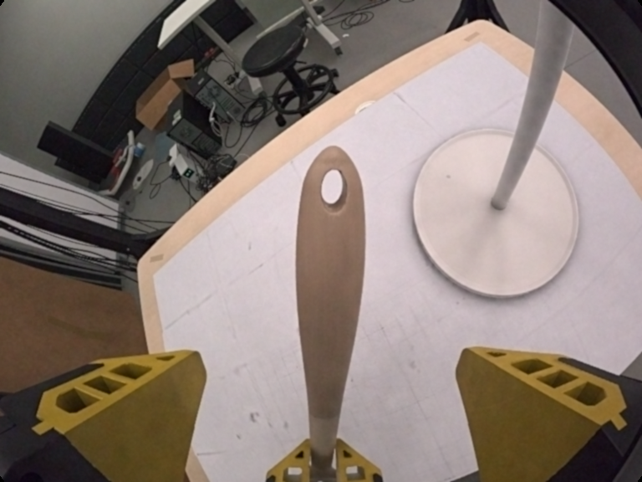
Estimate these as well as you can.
From where the picture was taken, the white utensil stand at (522,212) is about 9.7 inches away.
From where the picture was taken, the slotted skimmer spoon at (330,264) is about 3.5 inches away.
From where the picture was taken, the spot at (370,171) is about 14.2 inches away.
From where the picture was taken, the spot at (261,432) is about 12.6 inches away.
From where the picture was taken, the spot at (253,323) is about 14.8 inches away.
From where the picture was taken, the spot at (265,108) is about 58.1 inches away.
The depth of the spot at (532,334) is 8.7 inches.
Of the spot at (167,124) and the spot at (165,439), the more remote from the camera is the spot at (167,124).
